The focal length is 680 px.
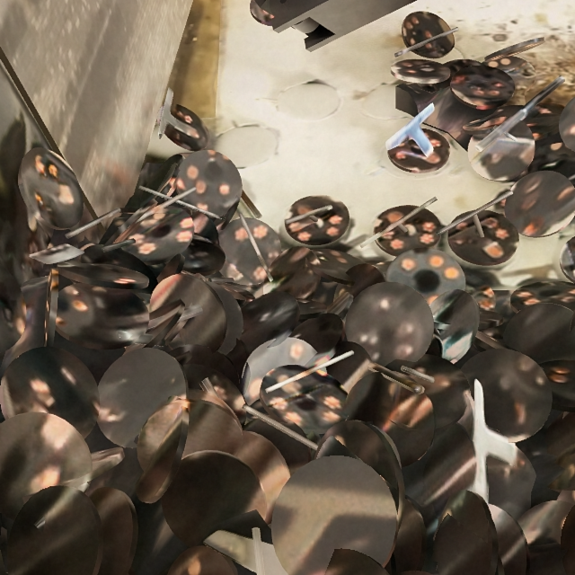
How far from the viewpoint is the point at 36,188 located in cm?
19.7

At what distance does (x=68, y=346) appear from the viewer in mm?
179

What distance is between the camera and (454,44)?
316 millimetres

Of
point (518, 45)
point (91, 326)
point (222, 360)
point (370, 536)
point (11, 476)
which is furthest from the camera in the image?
point (518, 45)

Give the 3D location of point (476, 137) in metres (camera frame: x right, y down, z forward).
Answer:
(0.075, -0.060, 0.270)

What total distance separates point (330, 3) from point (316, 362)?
123 mm

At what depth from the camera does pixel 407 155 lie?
0.277 m

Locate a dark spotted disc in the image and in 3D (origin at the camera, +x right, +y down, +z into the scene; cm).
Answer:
(411,70), at (5.2, -9.2, 28.8)

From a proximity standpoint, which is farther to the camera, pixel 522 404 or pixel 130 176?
pixel 130 176

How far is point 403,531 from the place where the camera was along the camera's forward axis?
0.512 ft

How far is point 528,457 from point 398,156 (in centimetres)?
13.9

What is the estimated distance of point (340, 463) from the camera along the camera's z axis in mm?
135

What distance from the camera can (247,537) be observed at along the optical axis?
0.147 metres

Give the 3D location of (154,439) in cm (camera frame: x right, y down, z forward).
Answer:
(-3.1, 3.6, 16.1)

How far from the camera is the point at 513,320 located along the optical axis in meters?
0.210

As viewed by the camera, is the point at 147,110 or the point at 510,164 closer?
the point at 510,164

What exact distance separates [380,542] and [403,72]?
21.4 centimetres

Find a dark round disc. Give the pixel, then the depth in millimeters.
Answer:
[415, 29], 313 millimeters

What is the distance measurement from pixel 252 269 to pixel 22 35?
106 mm
